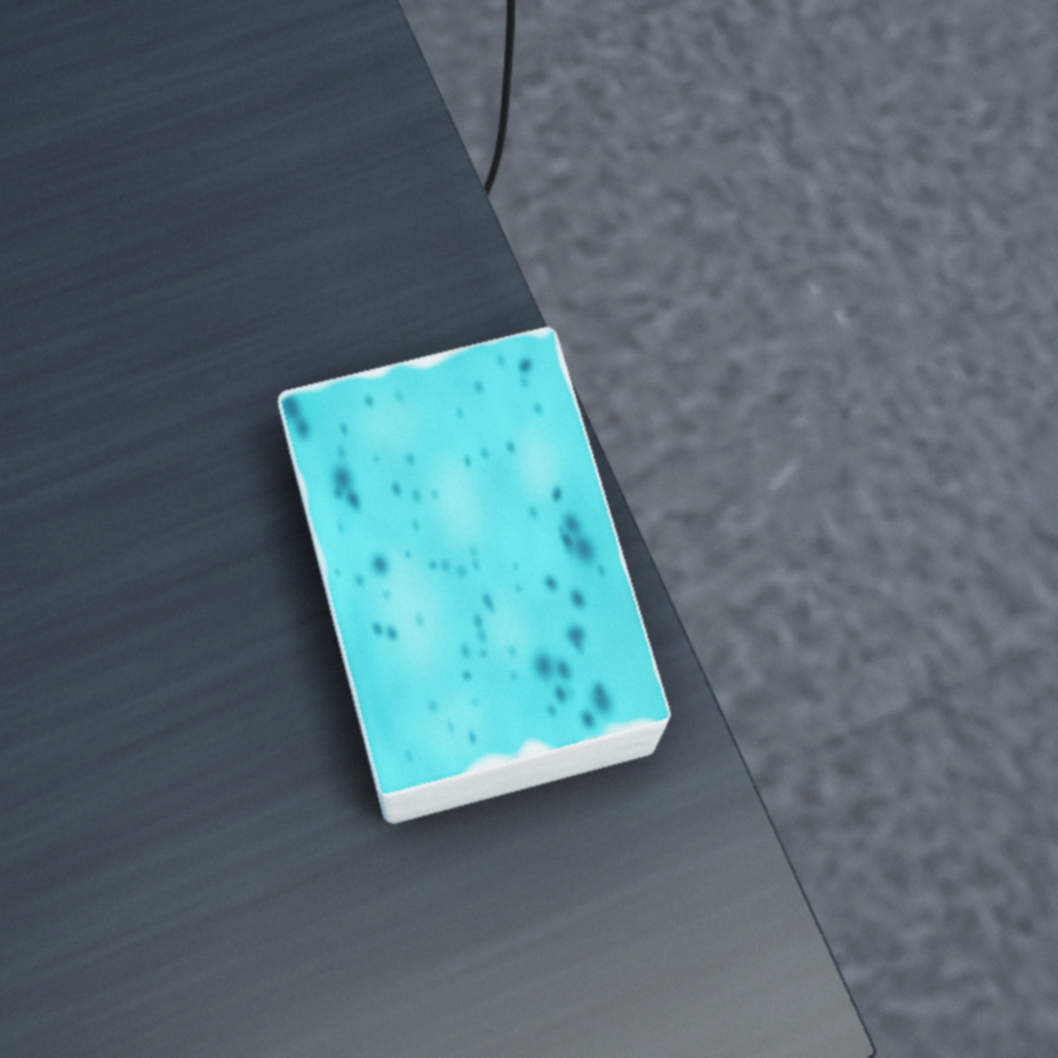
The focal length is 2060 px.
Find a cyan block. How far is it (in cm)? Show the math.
Position in the image: (475, 547)
Edges: (421, 357), (532, 786)
Apparent size = √((532 − 421)² + (786 − 357)²) = 443 px
Real size ≈ 7.5 cm
Distance from the camera = focal length × real size ÷ apparent size = 2060 × 7.5 ÷ 443 = 34.9 cm
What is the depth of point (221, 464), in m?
0.376
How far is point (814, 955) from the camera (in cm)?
35.4
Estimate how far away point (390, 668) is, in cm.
33.5
